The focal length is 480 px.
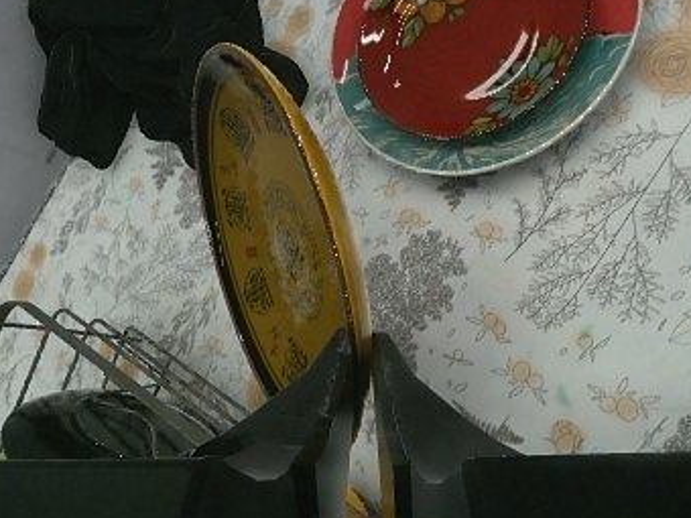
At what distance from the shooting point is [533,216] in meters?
0.304

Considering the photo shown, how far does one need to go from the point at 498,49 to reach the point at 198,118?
0.212 metres

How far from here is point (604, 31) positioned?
0.905 ft

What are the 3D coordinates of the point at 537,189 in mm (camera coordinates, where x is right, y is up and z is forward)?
(129, 47, 304)

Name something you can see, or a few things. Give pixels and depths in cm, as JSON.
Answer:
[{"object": "dark red floral plate", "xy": [498, 29], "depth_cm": 31.2}, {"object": "black cloth", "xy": [110, 1], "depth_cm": 44.4}, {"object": "patterned brown plate", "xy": [289, 281], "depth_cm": 20.0}]

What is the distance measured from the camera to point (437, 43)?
0.333 m

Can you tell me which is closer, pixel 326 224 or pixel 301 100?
pixel 326 224

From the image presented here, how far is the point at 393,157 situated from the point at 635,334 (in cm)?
18.8

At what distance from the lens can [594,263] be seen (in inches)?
11.12

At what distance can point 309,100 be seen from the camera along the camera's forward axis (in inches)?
16.02

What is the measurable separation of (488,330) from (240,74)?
0.226 m

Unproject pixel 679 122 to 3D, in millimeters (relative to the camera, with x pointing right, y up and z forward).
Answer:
(203, 83, 267)

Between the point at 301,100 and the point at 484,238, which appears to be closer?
the point at 484,238

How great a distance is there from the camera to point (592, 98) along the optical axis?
268 mm

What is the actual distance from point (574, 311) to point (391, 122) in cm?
17.3

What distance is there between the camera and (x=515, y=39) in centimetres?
30.5

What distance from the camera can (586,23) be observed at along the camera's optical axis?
270 mm

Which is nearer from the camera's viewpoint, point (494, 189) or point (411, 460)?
point (411, 460)
